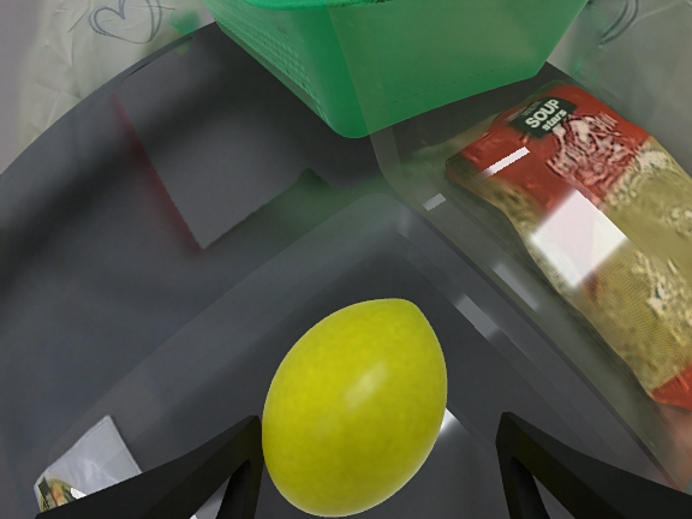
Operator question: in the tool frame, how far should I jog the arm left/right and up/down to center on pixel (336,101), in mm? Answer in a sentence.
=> To line the gripper up with pixel (336,101) in its own frame, it should move 21 mm to the left and 112 mm up.
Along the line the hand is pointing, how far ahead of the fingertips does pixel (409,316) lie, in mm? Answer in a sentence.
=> The approach depth from the fingertips to pixel (409,316) is about 7 mm.
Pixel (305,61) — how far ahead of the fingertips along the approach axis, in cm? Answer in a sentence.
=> Moving straight along its axis, the tool tip reaches the level of pixel (305,61) after 8.1 cm.
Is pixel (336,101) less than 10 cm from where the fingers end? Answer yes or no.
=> no
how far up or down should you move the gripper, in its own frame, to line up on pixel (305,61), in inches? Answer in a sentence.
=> The gripper's vertical error to pixel (305,61), expressed in its own frame, is 5.1 in up.
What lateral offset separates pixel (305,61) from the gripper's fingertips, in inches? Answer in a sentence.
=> Relative to the jaws, the side-to-side position of pixel (305,61) is 1.3 in to the left.
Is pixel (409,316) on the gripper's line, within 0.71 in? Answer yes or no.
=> no
